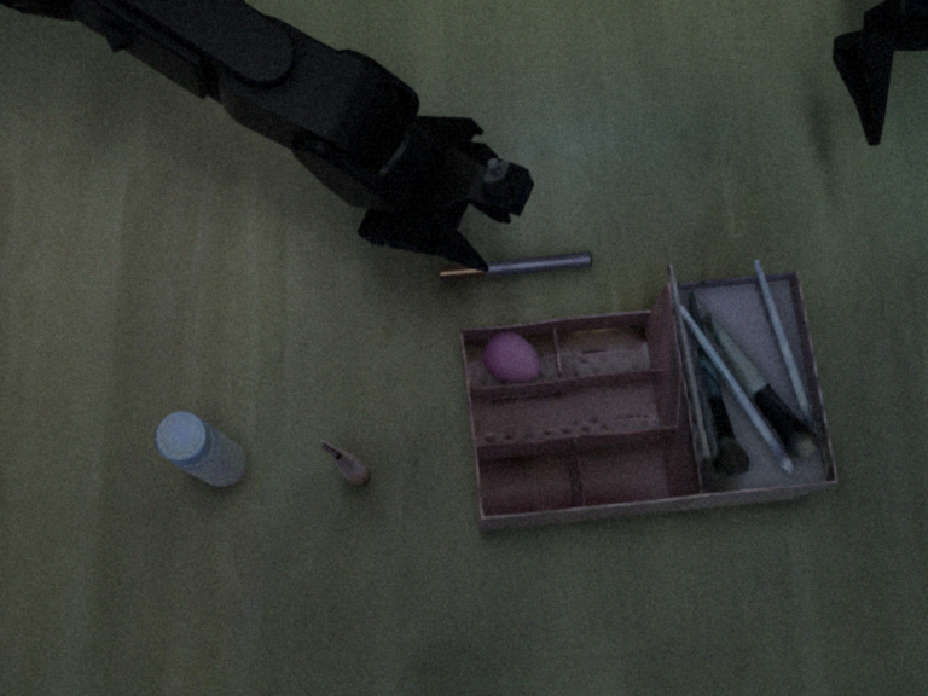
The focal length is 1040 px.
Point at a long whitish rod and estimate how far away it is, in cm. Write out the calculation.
Pixel: (782, 459)
Opposite edges: (679, 307), (792, 472)
Apparent size = sqrt((792 - 679)^2 + (472 - 307)^2) = 200 px
Real size: about 14.7 cm
Depth = focal length * real size / apparent size = 1040 * 14.7 / 200 = 76.4 cm
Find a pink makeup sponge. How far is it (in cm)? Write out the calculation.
Pixel: (506, 349)
Opposite edges: (483, 357), (538, 357)
Apparent size = 538 - 483 = 55 px
Real size: about 4.6 cm
Depth = focal length * real size / apparent size = 1040 * 4.6 / 55 = 87.0 cm
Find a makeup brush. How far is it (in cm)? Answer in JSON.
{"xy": [782, 421], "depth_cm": 76.7}
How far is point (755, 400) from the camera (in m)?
0.778
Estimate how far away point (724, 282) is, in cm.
80.0
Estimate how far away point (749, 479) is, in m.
0.775
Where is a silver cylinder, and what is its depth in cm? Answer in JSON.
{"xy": [551, 260], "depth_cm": 90.2}
